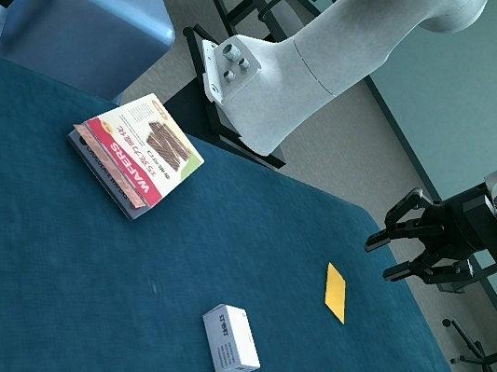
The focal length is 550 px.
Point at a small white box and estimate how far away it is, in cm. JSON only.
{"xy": [241, 356], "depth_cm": 49.4}
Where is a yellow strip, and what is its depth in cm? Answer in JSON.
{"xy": [334, 291], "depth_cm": 80.4}
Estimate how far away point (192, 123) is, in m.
0.848
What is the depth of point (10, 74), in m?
0.511
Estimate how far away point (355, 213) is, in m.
1.096
